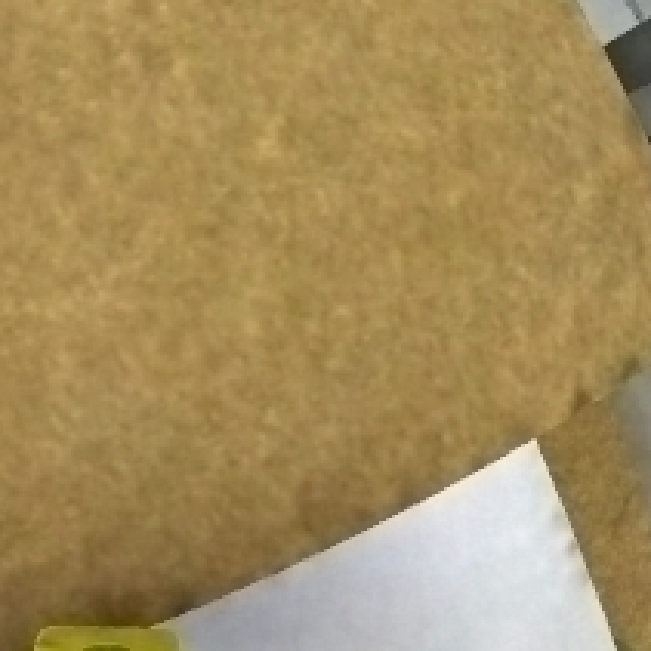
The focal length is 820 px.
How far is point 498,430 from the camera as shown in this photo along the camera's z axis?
0.267 m

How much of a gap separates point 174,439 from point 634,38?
224mm

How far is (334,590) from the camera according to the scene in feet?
1.238

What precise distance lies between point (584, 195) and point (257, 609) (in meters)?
0.232

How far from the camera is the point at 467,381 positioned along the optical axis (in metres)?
0.264

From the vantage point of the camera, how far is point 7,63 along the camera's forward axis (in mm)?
230

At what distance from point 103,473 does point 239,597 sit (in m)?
0.152

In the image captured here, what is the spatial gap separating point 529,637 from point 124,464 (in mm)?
262

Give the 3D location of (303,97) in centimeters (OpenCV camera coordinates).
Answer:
(-0.6, -7.1, 24.9)

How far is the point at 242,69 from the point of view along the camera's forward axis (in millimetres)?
245

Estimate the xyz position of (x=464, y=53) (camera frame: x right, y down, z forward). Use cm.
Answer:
(4.8, -8.8, 26.0)

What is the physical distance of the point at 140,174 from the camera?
0.787 ft

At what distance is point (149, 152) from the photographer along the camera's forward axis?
0.788ft

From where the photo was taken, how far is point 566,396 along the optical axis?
27.2 centimetres

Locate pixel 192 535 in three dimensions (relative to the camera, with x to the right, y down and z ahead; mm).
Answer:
(-40, 66, 248)

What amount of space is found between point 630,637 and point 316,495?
1.313 feet

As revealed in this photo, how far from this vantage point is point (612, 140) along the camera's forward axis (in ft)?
0.894

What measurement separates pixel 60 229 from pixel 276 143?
71 mm
